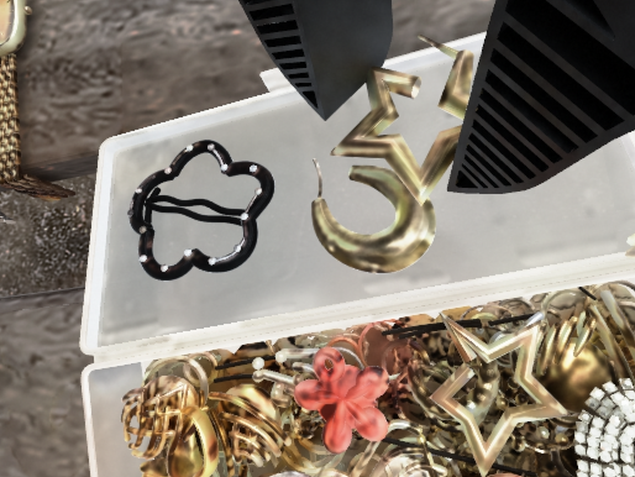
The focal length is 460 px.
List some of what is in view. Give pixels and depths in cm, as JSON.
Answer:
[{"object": "gold crescent hoop earring", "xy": [387, 252], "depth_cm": 11.4}, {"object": "cage earring", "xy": [156, 401], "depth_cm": 13.0}, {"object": "black flower clip", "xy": [135, 213], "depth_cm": 14.3}, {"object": "gold star earring", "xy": [383, 105], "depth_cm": 10.5}]

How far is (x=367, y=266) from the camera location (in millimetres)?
115

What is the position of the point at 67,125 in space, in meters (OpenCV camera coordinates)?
(-0.092, -0.042, 0.171)

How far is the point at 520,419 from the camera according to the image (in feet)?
0.370

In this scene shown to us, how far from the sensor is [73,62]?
0.172 m

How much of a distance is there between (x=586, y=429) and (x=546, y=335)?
23 mm

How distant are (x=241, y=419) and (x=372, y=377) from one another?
38 millimetres

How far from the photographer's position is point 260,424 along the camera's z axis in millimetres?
129

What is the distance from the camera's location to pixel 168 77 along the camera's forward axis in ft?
0.532

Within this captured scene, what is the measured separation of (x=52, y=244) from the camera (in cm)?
71.3

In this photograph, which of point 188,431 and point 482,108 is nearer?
point 482,108

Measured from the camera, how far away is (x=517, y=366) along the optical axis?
11.5 centimetres

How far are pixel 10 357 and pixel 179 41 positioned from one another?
0.419 ft

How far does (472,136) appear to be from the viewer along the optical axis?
7.7cm

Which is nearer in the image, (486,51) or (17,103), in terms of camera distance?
(486,51)

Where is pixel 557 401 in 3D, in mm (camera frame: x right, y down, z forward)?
(61, 41, 116)

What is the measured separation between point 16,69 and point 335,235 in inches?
5.83

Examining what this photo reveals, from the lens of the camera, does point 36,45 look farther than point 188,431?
Yes
